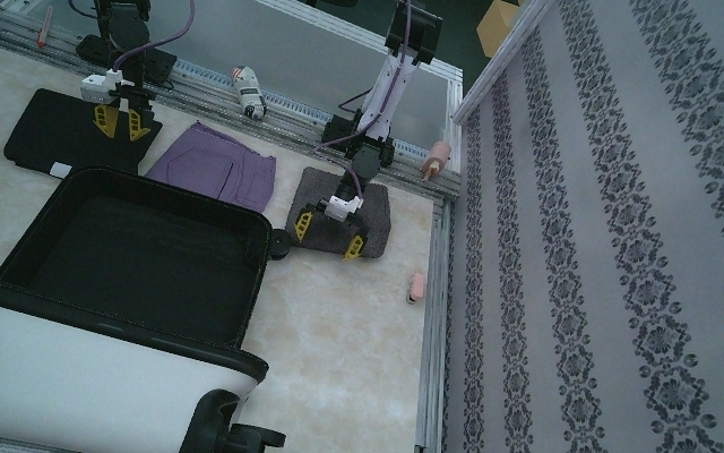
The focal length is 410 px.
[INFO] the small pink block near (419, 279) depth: 36.4 inches
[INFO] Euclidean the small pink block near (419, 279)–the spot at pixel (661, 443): 21.3 inches
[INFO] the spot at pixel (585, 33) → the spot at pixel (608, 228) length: 17.5 inches
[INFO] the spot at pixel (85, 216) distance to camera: 30.2 inches
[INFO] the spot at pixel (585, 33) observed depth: 31.6 inches
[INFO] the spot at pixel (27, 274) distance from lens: 26.3 inches
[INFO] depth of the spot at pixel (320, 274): 35.0 inches
